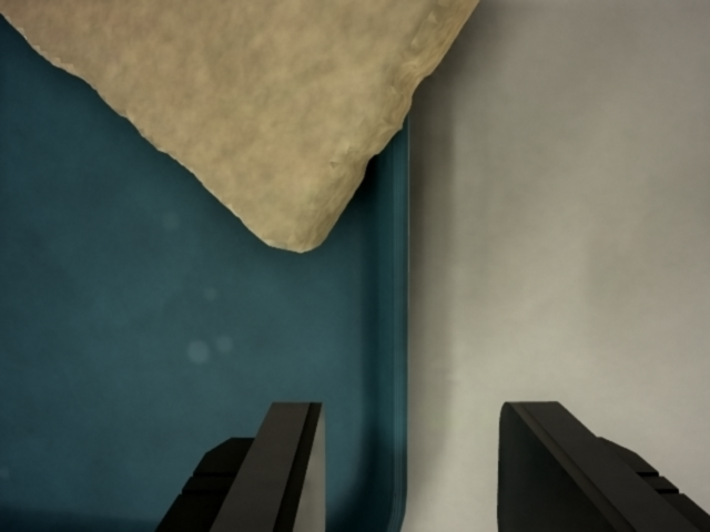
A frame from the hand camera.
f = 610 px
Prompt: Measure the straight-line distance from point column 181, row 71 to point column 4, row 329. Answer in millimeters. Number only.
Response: 85

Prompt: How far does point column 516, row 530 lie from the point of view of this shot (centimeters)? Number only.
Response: 7.6

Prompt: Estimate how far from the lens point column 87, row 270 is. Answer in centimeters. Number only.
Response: 14.6

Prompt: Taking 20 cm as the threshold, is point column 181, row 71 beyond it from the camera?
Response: no

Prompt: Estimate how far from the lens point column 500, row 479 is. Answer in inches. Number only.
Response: 3.3

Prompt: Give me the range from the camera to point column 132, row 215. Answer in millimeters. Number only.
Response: 142

